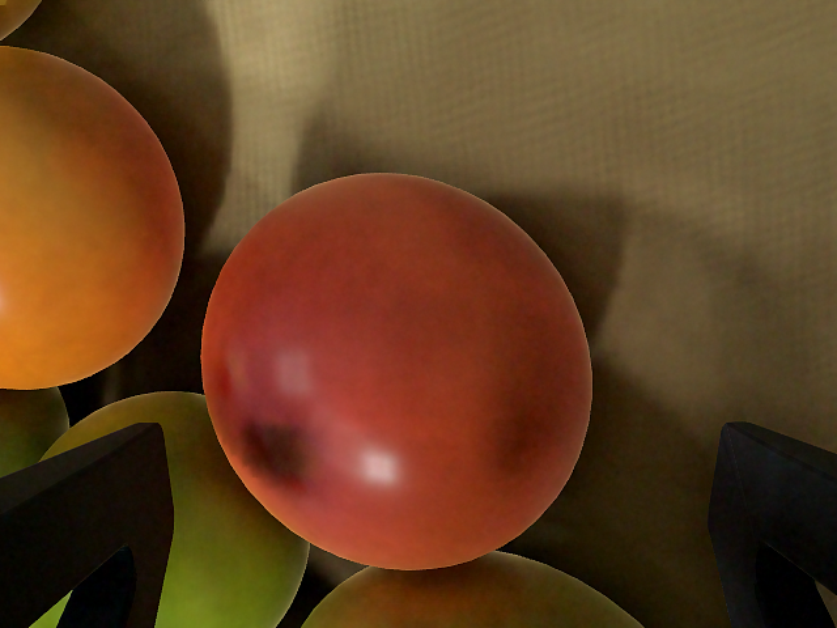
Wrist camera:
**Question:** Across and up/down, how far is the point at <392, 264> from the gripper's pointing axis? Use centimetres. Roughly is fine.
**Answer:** 1 to the left / 2 up

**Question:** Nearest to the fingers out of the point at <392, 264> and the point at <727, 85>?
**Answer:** point at <392, 264>

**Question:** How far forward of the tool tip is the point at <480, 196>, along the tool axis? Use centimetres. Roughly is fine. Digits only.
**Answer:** 5

